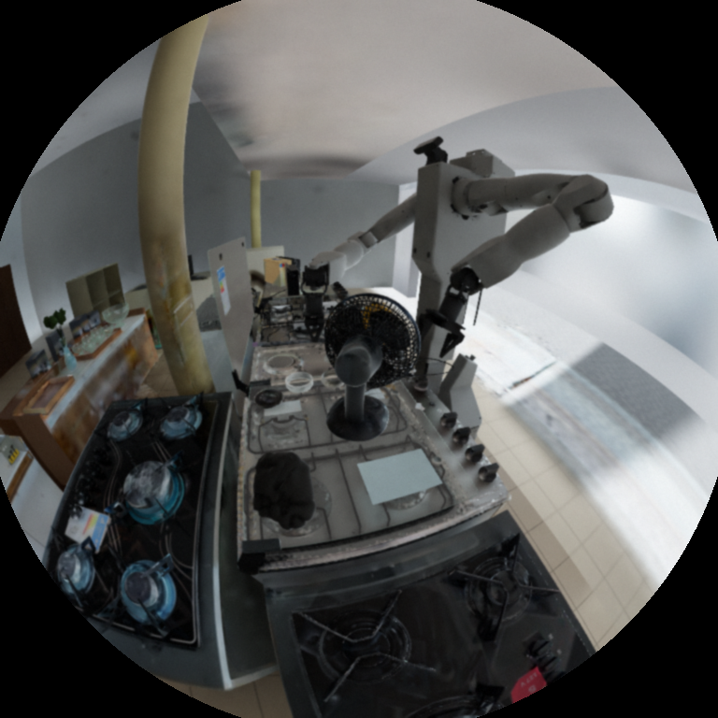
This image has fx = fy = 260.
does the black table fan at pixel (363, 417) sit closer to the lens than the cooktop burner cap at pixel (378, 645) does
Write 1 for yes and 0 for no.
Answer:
0
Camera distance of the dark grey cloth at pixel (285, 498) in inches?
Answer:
14 inches
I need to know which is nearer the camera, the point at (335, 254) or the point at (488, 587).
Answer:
the point at (488, 587)
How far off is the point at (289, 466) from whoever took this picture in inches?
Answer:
16 inches
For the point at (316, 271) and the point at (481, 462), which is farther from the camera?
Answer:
the point at (316, 271)
